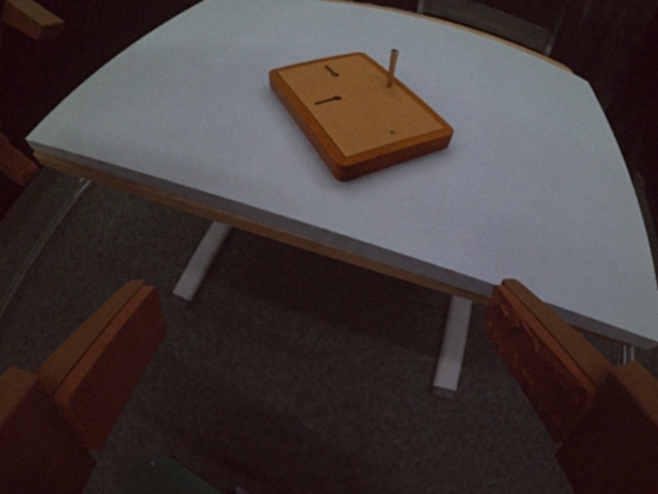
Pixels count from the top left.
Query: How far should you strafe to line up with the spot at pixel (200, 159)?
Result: 109 millimetres to the left
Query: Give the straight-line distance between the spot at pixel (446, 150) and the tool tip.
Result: roughly 268 millimetres
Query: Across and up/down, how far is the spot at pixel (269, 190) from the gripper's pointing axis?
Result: 41 millimetres to the left, 17 millimetres down
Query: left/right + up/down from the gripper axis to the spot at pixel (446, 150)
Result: 119 millimetres to the right, 13 millimetres up
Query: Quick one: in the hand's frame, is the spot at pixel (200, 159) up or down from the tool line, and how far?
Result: 8 millimetres up
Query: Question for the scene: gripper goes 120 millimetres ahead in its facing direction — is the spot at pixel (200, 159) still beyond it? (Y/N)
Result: Y
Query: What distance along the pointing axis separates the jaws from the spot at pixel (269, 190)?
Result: roughly 198 millimetres
